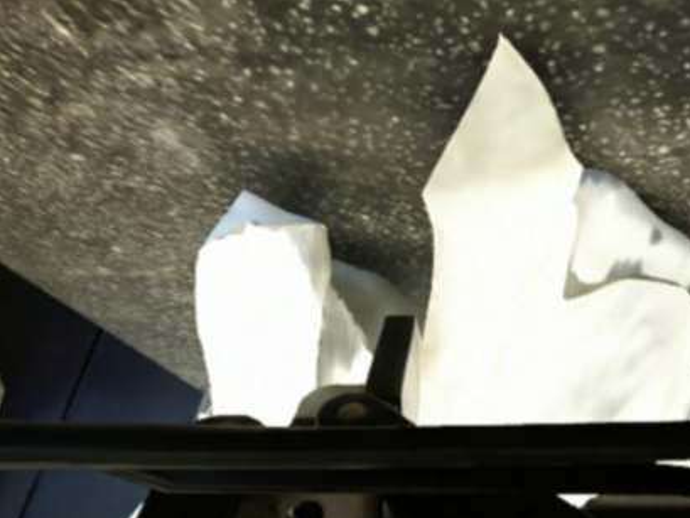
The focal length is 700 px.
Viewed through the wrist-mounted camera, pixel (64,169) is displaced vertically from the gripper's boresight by 19 millimeters up.
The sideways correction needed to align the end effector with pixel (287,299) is 80 millimeters to the left.
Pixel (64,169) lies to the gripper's left.
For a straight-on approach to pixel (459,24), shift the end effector 34 millimeters to the left and 71 millimeters up.
